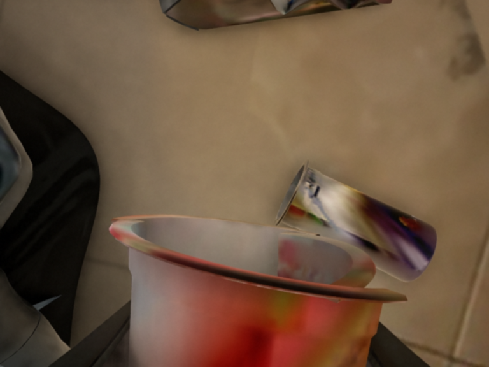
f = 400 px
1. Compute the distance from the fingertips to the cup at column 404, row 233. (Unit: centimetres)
15.2
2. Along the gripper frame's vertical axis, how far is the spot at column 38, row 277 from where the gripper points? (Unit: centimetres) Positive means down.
7.2
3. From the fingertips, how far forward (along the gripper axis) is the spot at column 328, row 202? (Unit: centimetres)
12.1
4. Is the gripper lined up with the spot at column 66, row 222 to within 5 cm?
no
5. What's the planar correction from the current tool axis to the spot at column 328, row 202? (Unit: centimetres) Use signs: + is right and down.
(4.8, 3.4)
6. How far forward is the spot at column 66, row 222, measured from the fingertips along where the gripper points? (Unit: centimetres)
12.9
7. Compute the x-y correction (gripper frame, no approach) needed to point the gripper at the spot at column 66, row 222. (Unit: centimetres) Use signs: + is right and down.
(-10.2, 5.1)
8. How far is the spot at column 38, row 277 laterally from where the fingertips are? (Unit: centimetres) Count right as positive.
-11.2
